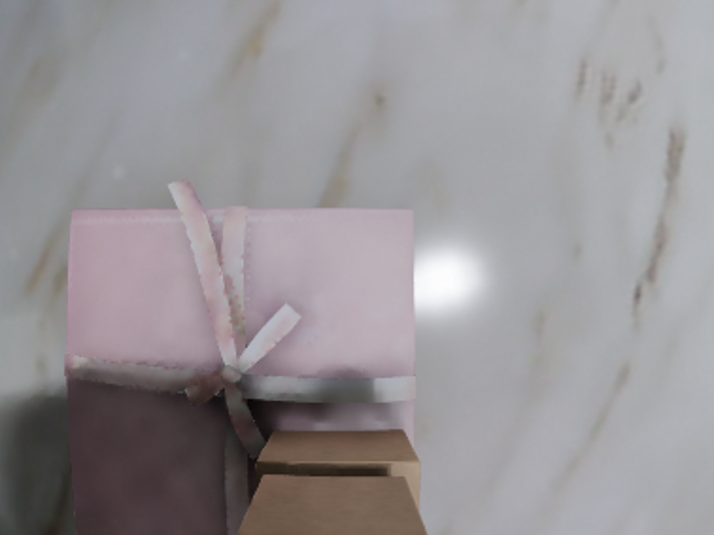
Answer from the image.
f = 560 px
ok so point (34, 399) and the pink gift box lid at (237, 320), which one is further away from the camera in this shot
A: the pink gift box lid at (237, 320)
B: point (34, 399)
B: point (34, 399)
Estimate the true distance between point (609, 154) and the pink gift box lid at (237, 320).
A: 0.675 m
B: 0.231 m
C: 0.395 m
D: 1.153 m
B: 0.231 m
Quick one: depth of point (17, 439)?
A: 0.283 m
B: 0.481 m
A: 0.283 m
How far apart are point (17, 439) and point (34, 399) in real space, point to point?
A: 0.007 m
B: 0.030 m
C: 0.014 m
D: 0.061 m
B: 0.030 m
Say how far point (240, 21) is from point (23, 286).
A: 0.203 m
B: 0.100 m
A: 0.203 m
What depth would a depth sensor at the camera report for point (240, 21)?
A: 0.304 m
B: 0.156 m
A: 0.304 m
